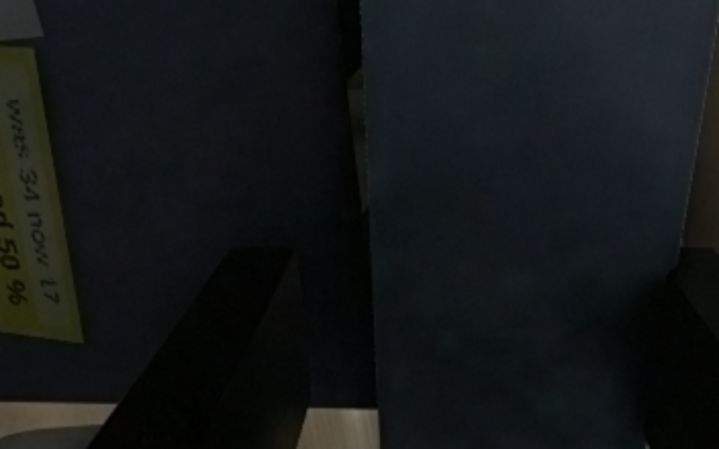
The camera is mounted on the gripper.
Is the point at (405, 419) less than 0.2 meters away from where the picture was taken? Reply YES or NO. YES
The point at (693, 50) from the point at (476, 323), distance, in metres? about 0.03 meters
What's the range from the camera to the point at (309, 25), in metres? about 0.07 meters
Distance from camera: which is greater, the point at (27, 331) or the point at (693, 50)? the point at (27, 331)
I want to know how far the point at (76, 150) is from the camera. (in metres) about 0.09 meters
